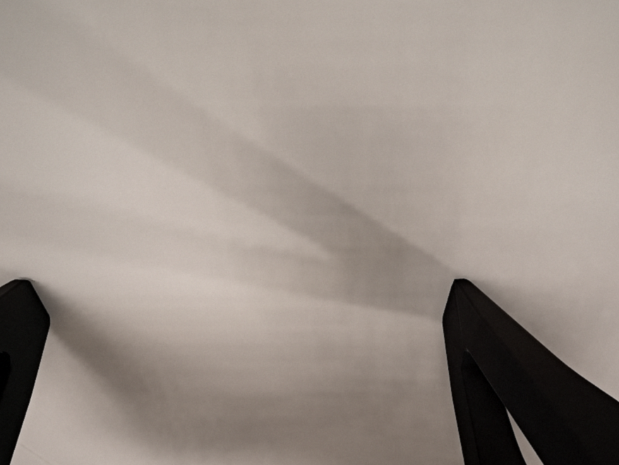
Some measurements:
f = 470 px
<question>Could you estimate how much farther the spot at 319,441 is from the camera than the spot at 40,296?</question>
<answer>4.5 centimetres</answer>
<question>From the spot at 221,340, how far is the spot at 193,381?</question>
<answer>2.1 centimetres</answer>
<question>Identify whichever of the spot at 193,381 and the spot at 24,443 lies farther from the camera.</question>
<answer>The spot at 24,443</answer>
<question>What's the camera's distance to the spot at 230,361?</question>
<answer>12.0 centimetres</answer>
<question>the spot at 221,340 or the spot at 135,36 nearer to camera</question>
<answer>The spot at 135,36</answer>
